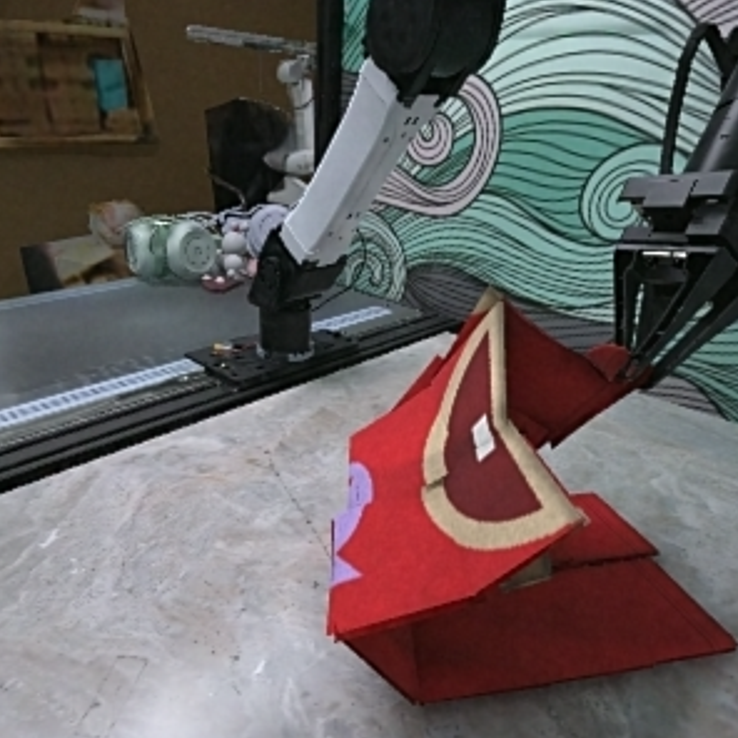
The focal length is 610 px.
### What distance separates the spot at pixel (584, 372) from the camera? Answer in a sentence.
In this image, the depth of the spot at pixel (584, 372) is roughly 385 millimetres.

### What distance separates the green headset at (195, 260) from the camera? Answer in a sentence.
In this image, the depth of the green headset at (195, 260) is roughly 1040 millimetres.

### What distance separates the spot at pixel (432, 245) from the camera? Answer in a sentence.
In this image, the depth of the spot at pixel (432, 245) is roughly 973 millimetres.

### What distance separates the spot at pixel (612, 130) from the camera? Answer in a sentence.
In this image, the depth of the spot at pixel (612, 130) is roughly 778 millimetres.

### What distance separates the spot at pixel (699, 11) from the camera? Answer in a sentence.
In this image, the depth of the spot at pixel (699, 11) is roughly 705 millimetres.

### What distance separates the spot at pixel (295, 569) from the camera? Answer in a sentence.
In this image, the depth of the spot at pixel (295, 569) is roughly 410 millimetres.

